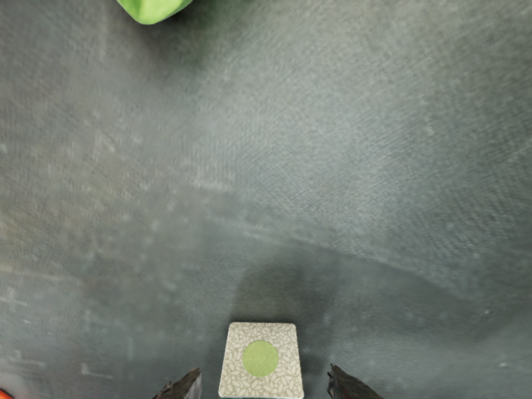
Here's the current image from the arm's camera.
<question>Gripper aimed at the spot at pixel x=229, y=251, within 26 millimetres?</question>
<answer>No</answer>
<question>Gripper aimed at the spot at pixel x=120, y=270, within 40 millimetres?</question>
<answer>No</answer>
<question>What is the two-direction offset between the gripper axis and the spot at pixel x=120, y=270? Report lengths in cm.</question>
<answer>7.1 centimetres left / 4.7 centimetres up</answer>
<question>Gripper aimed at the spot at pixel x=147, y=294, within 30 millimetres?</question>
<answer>No</answer>
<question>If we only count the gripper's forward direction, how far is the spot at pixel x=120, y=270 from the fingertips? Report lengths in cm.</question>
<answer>1.2 centimetres</answer>
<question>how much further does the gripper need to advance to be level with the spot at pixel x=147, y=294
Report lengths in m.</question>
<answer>0.016 metres</answer>
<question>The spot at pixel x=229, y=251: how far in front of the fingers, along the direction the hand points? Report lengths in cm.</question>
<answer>0.8 centimetres</answer>
